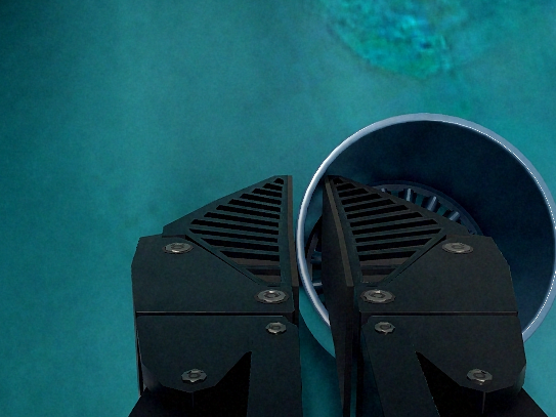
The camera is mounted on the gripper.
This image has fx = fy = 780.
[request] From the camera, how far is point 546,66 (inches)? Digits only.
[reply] 9.7
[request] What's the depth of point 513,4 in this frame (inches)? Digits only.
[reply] 9.9
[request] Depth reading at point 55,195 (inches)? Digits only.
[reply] 9.3
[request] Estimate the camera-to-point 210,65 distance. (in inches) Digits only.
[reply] 9.7
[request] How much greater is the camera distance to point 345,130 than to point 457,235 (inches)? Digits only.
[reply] 3.6
